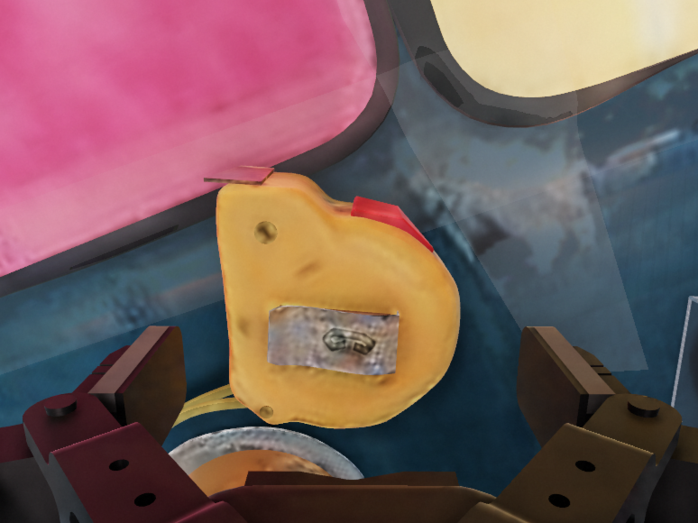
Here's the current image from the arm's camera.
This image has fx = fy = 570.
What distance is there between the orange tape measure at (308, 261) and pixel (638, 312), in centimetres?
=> 11.7 cm
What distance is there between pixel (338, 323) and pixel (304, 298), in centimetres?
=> 1.2 cm
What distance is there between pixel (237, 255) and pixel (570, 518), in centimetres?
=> 10.4 cm
